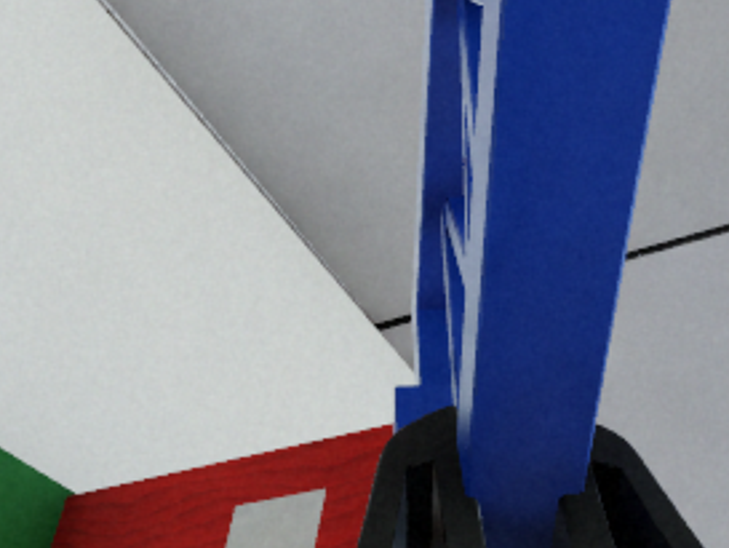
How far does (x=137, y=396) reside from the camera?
1.403 feet

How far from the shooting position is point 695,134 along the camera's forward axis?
443 millimetres

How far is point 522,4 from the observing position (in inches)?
3.04

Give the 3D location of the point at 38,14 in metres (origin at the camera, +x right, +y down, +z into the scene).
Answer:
(-0.107, -0.084, 0.437)

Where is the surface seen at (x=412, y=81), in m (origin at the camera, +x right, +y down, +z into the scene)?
(0.017, -0.066, 0.459)

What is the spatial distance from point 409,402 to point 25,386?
241 mm

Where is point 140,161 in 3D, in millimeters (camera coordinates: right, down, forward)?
(-78, -38, 458)

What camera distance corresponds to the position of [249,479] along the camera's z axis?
0.286m

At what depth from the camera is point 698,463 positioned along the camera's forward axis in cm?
56.8

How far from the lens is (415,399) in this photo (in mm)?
178

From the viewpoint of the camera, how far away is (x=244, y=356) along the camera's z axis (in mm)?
476

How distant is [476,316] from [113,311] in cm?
34.6

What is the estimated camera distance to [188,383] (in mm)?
449

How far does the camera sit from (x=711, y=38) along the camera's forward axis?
41.6 cm
